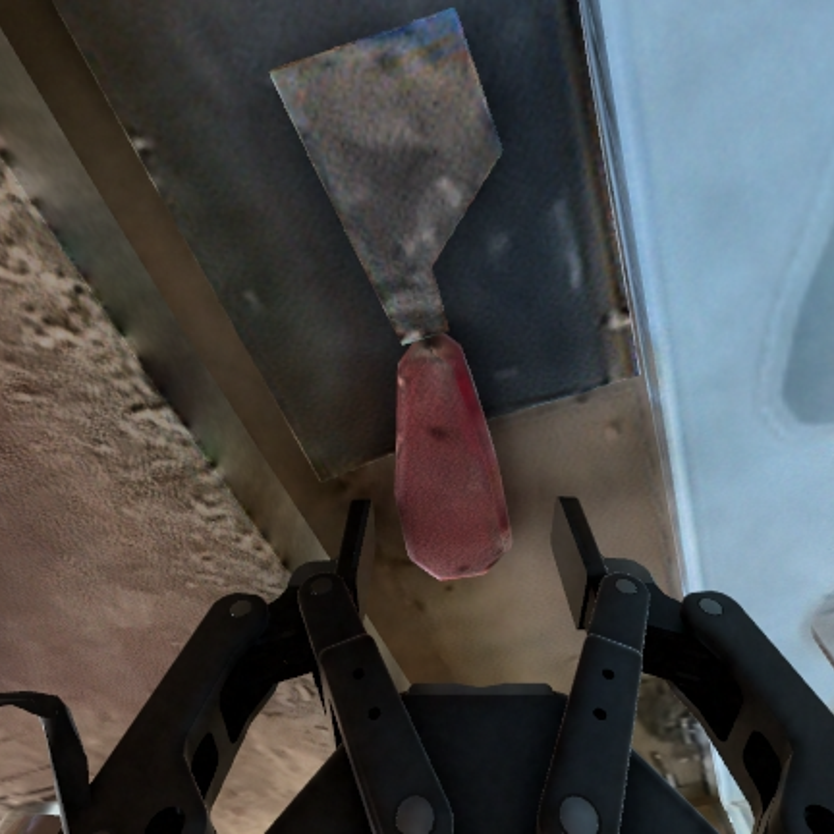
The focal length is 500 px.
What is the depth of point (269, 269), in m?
0.133
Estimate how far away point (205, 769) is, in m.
0.105
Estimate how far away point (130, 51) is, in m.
0.110
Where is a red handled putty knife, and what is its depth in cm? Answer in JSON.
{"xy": [398, 195], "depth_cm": 11.1}
